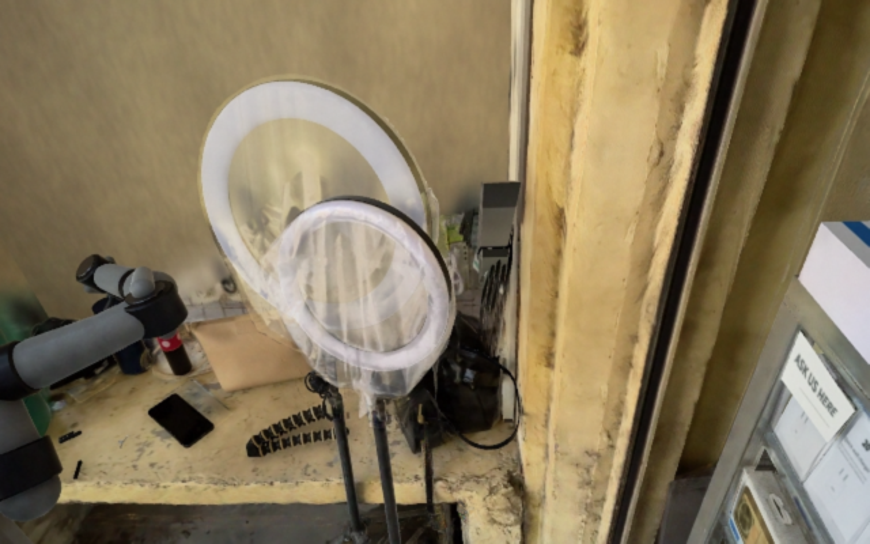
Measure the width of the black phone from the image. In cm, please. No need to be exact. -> 8 cm.
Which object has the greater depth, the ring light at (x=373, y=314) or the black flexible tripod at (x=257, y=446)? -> The black flexible tripod.
